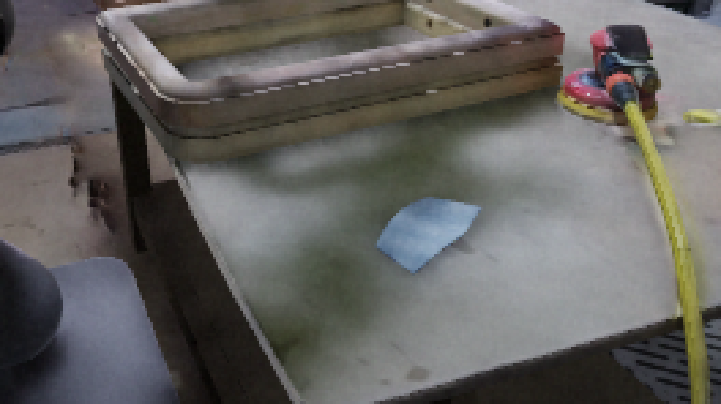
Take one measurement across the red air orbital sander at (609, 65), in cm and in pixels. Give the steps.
Physical size ~ 10.8 cm
Endpoints: (609, 24), (609, 125)
Size in pixels = 125 - 24 = 101 px
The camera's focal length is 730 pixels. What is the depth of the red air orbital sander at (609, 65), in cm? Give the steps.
Distance = focal length * physical size / size in pixels = 730 * 10.8 / 101 = 78.1 cm
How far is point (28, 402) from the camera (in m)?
1.102
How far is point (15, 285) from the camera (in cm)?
108.5
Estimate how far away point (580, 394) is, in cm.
122.5
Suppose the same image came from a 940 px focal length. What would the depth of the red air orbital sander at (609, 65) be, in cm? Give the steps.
Distance = focal length * physical size / size in pixels = 940 * 10.8 / 101 = 100.5 cm
